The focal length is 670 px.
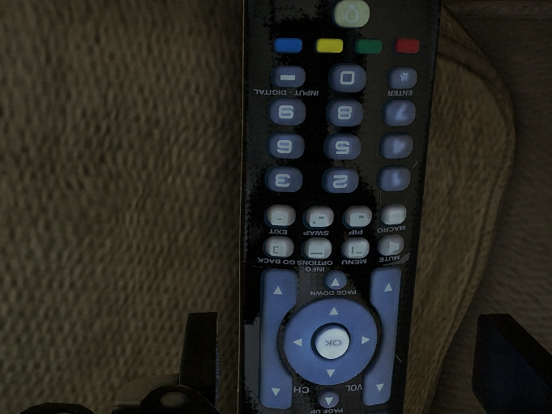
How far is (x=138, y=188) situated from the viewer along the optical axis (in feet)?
0.561

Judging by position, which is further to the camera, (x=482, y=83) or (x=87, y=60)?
(x=482, y=83)

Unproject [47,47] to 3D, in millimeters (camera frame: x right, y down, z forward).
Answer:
(-54, -37, 153)

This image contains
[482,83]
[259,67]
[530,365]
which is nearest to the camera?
[530,365]

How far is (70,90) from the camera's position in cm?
15.6

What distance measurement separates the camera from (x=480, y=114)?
23.9cm

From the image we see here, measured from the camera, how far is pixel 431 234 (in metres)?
0.236

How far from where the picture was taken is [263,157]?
166 millimetres

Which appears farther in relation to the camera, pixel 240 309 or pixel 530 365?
pixel 240 309

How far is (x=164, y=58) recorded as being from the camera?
0.170 m

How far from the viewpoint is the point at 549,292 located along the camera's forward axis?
23.3 centimetres

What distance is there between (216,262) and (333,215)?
0.041 m

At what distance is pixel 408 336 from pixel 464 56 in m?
0.103

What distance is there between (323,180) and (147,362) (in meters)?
0.071

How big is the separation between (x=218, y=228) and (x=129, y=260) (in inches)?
1.09

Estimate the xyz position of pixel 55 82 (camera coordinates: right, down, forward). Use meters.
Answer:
(-0.052, -0.029, 0.154)

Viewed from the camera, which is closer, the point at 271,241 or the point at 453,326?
the point at 271,241

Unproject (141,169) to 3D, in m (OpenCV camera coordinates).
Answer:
(-0.035, -0.010, 0.171)

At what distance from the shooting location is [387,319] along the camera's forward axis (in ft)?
0.595

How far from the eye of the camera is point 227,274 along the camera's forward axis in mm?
193

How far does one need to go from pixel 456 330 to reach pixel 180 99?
0.477ft

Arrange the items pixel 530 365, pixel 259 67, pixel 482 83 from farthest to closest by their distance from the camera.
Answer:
pixel 482 83
pixel 259 67
pixel 530 365

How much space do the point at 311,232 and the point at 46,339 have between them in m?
0.072
